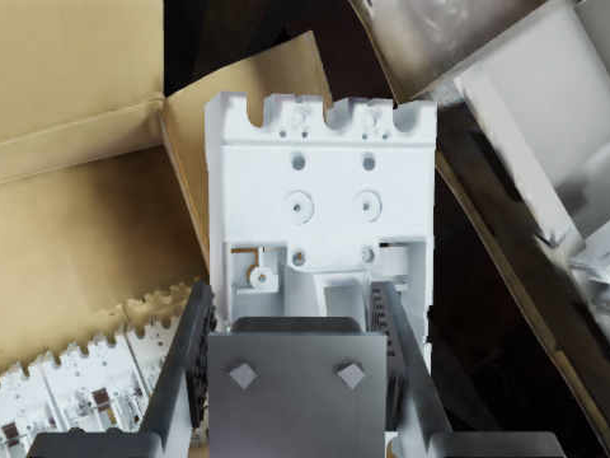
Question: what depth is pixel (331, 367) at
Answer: 8.2 cm

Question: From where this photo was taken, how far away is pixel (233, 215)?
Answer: 16.8 cm

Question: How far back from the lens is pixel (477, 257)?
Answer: 76.7 cm

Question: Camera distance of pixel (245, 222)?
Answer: 17.0 cm

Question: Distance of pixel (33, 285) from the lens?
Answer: 51.6 cm

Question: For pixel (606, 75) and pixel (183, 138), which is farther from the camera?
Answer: pixel (183, 138)

